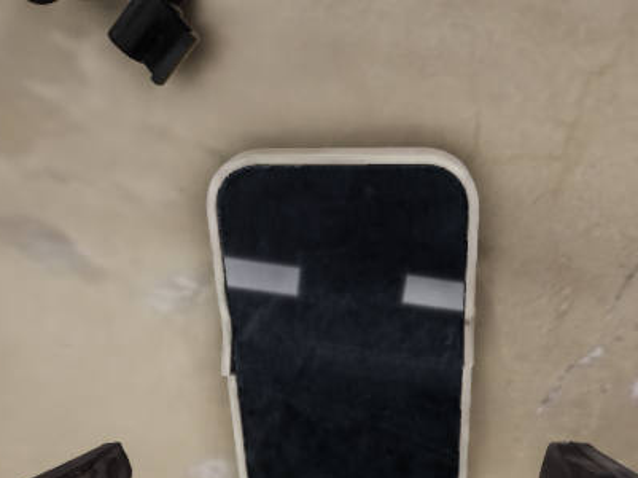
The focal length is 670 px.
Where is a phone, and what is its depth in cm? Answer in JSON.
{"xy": [379, 230], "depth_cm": 18.9}
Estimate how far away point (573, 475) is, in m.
0.13
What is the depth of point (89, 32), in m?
0.18
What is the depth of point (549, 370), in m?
0.22
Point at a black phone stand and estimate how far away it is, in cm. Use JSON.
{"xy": [174, 39], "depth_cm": 17.2}
